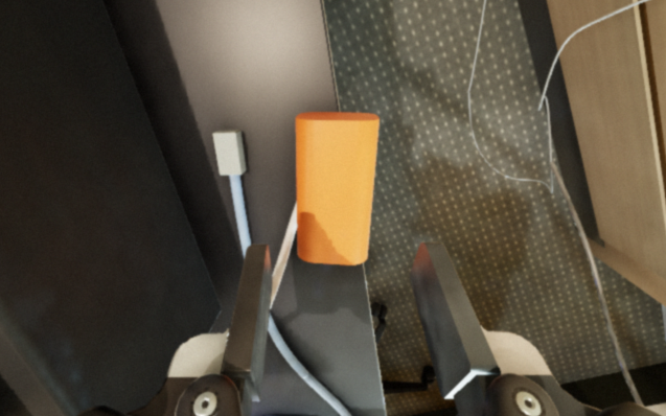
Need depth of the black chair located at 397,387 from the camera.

Roughly 113.4 centimeters.

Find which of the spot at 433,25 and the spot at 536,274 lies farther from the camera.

The spot at 536,274.

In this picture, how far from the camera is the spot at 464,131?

Roughly 85.7 centimeters.

